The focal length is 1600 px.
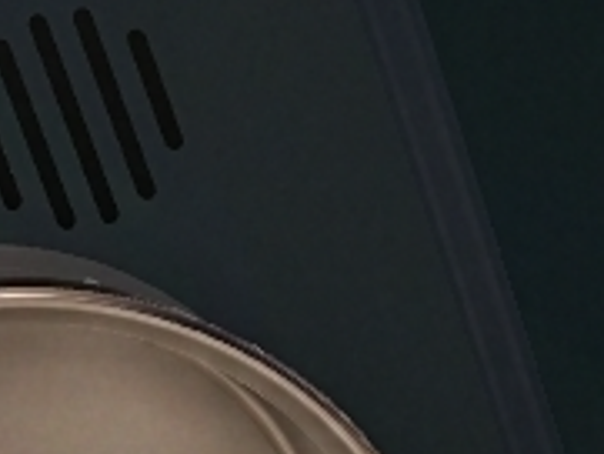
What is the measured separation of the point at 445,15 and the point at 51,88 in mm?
51

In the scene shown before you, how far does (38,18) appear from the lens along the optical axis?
0.662 feet

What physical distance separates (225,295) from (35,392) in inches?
1.18

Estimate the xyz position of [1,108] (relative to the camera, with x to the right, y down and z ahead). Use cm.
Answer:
(-3.9, -1.5, 20.3)

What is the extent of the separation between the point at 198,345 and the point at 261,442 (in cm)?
3.8

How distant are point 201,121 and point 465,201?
36mm

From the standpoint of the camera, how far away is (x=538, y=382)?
0.724 feet

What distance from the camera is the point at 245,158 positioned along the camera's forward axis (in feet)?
0.690

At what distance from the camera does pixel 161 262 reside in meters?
0.211

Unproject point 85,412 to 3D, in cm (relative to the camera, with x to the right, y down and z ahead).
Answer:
(-2.7, 2.3, 20.0)

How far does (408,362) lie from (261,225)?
2.8 cm

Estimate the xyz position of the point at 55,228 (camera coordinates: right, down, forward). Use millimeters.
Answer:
(-32, 0, 208)

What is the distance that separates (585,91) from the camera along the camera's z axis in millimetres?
214

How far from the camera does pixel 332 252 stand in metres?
0.215

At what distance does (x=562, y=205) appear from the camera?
0.710 feet

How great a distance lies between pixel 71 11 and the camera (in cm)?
20.3

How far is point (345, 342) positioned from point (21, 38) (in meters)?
0.059

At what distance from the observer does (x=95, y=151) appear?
207 millimetres
